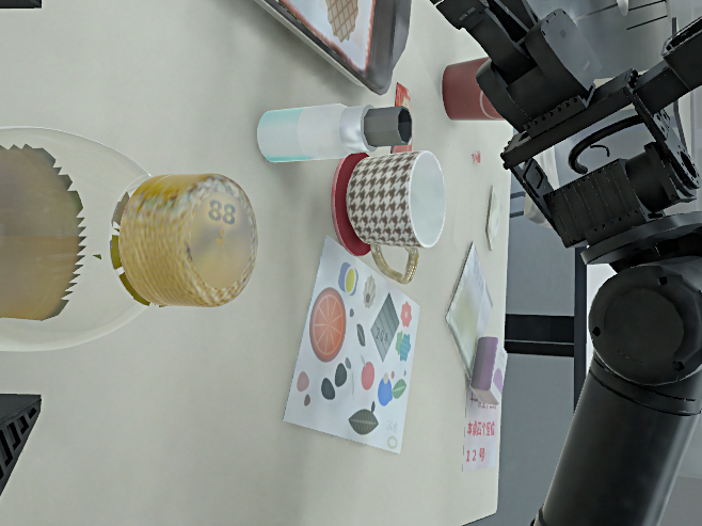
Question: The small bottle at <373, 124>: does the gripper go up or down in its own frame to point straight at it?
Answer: up

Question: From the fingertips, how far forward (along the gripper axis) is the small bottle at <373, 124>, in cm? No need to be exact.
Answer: roughly 26 centimeters

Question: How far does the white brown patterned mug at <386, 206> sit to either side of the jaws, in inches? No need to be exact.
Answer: right 5 inches

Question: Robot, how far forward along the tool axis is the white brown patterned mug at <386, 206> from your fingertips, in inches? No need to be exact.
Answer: roughly 15 inches

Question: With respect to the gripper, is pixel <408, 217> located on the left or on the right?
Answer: right

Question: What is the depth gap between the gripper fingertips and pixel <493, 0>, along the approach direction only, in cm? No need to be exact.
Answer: roughly 29 centimeters

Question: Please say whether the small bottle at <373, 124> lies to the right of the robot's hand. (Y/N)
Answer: Y

